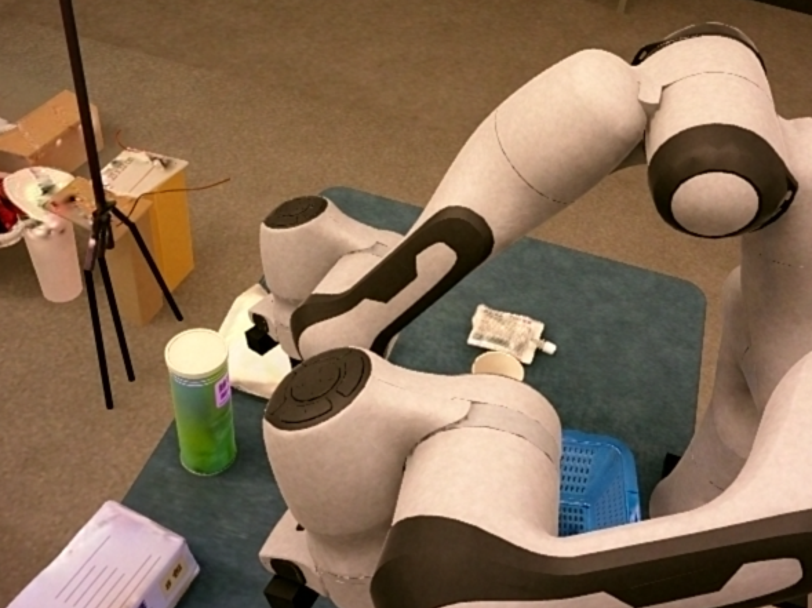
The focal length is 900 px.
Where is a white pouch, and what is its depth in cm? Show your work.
Position in the image: (521, 332)
Edges: (472, 321), (544, 345)
Size in pixels = √((544 - 472)² + (345 - 321)²) = 76 px
True size ≈ 11.6 cm
Distance = focal length × true size / size in pixels = 900 × 11.6 / 76 = 137.4 cm
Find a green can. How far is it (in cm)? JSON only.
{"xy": [204, 396], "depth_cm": 104.1}
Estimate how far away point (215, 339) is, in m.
1.051
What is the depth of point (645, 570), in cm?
45.3
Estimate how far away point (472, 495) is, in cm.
48.6
